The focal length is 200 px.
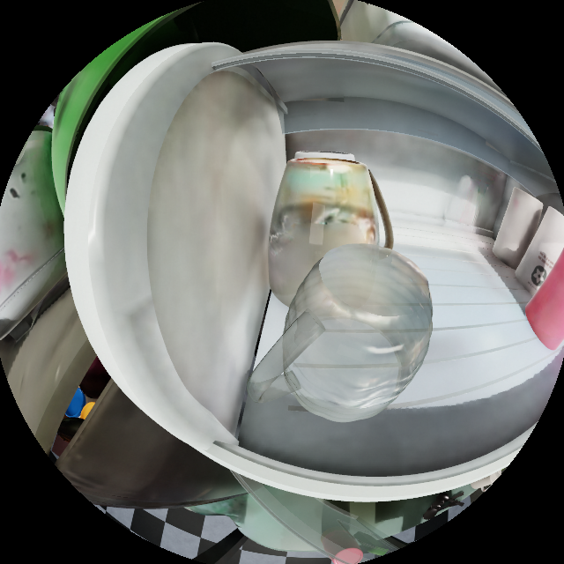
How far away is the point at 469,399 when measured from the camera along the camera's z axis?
74 mm

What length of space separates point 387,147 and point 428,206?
0.130 meters

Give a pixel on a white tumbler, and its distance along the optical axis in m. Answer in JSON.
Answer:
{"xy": [507, 252], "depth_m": 0.176}

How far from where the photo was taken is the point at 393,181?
26.2 cm

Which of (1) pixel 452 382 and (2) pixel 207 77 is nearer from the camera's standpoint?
(2) pixel 207 77

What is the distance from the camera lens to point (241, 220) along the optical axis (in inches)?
4.00

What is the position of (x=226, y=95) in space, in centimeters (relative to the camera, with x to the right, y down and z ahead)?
(-2.5, -8.3, 6.0)

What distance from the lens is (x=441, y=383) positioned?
3.55 inches

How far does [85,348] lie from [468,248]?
0.451m

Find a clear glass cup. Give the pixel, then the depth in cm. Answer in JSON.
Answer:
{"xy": [355, 363], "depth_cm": 5.9}

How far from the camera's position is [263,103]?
0.118 m

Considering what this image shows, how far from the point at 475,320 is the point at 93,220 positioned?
0.234 m

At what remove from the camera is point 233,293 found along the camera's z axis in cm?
9.5

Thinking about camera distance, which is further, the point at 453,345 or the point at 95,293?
the point at 453,345

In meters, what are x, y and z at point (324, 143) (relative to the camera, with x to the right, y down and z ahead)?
(0.063, -0.206, 0.245)

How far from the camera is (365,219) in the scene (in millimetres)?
111

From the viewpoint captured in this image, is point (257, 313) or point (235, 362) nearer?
point (235, 362)

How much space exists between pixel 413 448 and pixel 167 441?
159 millimetres

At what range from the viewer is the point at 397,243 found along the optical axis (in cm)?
22.8
